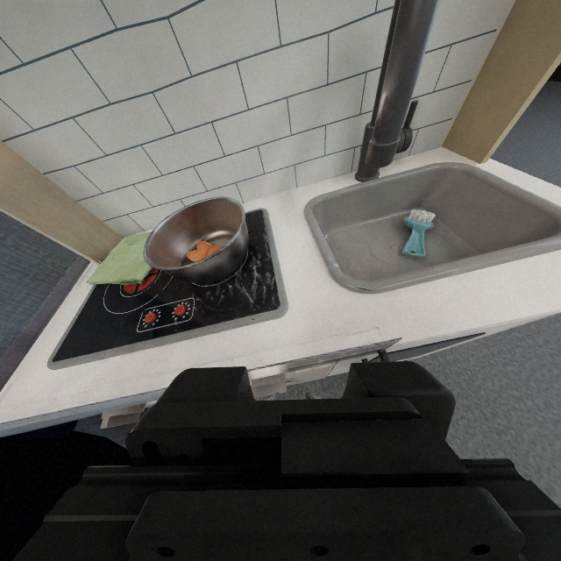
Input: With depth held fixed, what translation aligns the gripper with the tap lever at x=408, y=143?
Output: Correction is 166 millimetres to the right and 257 millimetres up.
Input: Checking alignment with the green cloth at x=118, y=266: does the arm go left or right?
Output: Going by the photo, left.
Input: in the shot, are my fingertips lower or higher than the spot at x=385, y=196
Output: The fingertips are lower in the shot.
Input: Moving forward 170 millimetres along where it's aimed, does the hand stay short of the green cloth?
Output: no
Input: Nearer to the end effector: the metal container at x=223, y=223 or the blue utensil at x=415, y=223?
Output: Looks like the metal container.
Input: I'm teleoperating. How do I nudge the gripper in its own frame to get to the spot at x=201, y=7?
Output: About 84 millimetres to the left, 332 millimetres up and 98 millimetres forward.
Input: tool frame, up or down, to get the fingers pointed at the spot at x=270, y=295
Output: For pointing at the spot at x=270, y=295, the required vertical shift in the gripper's frame is up.
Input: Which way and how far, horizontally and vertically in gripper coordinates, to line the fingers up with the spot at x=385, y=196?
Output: Aligning the claw with the spot at x=385, y=196 in the gripper's frame takes 159 millimetres to the right and 194 millimetres up.
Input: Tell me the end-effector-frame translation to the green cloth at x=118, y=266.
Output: The fingertips will meet the green cloth at x=118, y=266 after a gripper-frame move of 255 millimetres to the left, 87 millimetres up and 132 millimetres forward.
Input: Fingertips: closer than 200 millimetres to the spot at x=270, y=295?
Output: yes
